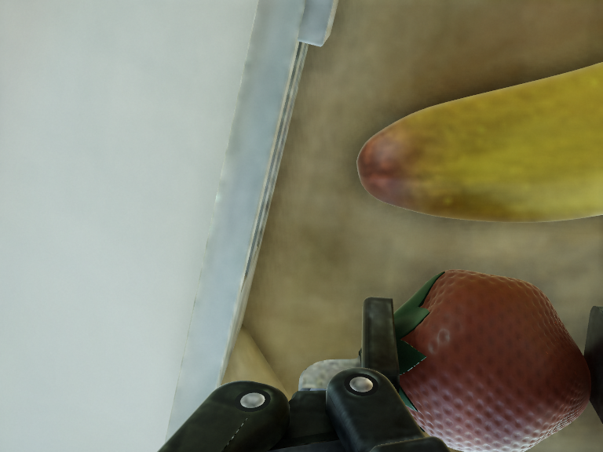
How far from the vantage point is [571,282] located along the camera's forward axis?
0.630 ft

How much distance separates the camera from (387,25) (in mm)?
174

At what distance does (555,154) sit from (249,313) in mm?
99

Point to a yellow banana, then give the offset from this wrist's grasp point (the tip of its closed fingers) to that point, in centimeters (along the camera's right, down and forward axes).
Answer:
[431,171], offset (-1.5, -3.8, -1.3)

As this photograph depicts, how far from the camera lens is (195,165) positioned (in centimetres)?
19.5

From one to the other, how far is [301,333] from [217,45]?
8.5cm

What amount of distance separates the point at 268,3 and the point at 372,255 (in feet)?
0.286

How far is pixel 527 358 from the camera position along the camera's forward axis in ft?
0.470

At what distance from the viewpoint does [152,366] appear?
0.216 meters

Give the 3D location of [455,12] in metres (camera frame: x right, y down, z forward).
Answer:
(0.039, -0.054, 0.172)

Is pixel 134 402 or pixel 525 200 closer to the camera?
pixel 525 200

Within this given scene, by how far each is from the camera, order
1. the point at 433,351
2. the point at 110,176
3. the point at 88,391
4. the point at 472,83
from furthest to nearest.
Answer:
the point at 88,391 → the point at 110,176 → the point at 472,83 → the point at 433,351

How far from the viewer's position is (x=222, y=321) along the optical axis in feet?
0.486

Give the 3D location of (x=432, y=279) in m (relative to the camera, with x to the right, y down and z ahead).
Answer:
(0.032, 0.013, 0.166)

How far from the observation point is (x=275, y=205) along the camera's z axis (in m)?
0.191

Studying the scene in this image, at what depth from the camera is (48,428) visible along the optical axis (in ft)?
0.741

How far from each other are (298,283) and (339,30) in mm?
71

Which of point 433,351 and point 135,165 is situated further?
point 135,165
